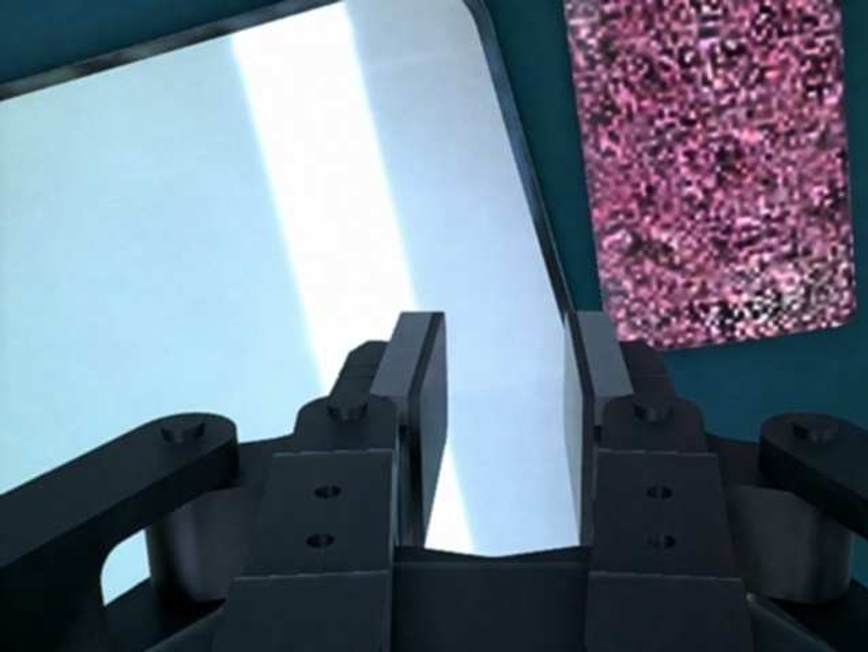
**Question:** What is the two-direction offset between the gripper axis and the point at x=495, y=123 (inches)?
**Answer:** You'd move 0.1 inches left and 1.1 inches up.

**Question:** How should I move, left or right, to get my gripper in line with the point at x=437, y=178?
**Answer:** Left for the point at x=437, y=178.

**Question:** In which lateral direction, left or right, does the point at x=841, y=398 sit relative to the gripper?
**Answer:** Right.

